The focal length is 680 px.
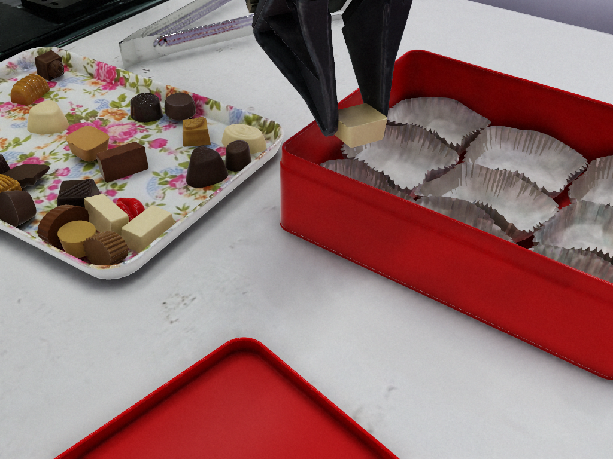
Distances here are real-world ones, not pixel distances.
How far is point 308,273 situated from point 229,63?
31.7cm

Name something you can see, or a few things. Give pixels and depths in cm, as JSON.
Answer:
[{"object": "white square chocolate", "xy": [363, 131], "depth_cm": 40.7}, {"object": "red box", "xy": [364, 215], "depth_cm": 42.9}, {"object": "brown chocolate", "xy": [100, 253], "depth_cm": 43.6}, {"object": "paper cup", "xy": [535, 168], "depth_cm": 54.7}, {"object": "small tan chocolate", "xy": [196, 129], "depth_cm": 55.0}]

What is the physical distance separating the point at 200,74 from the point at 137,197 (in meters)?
0.210

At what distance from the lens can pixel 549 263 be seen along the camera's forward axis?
0.368 m

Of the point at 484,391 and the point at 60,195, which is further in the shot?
the point at 60,195

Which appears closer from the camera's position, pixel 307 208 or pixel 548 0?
pixel 307 208

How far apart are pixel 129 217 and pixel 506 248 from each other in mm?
255

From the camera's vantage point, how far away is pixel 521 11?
86.2cm

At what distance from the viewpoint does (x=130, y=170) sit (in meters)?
0.524

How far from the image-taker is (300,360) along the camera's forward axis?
0.394 meters

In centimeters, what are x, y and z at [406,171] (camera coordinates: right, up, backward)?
(8.0, 4.7, -54.1)

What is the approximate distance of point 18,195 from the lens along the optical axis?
468 mm

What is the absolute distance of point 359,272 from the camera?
1.485 feet

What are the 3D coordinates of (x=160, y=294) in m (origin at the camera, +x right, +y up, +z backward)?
(-0.093, -0.042, -0.433)

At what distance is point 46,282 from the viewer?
439mm

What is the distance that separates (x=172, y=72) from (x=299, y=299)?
13.20 inches

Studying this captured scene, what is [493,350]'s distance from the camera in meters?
0.402
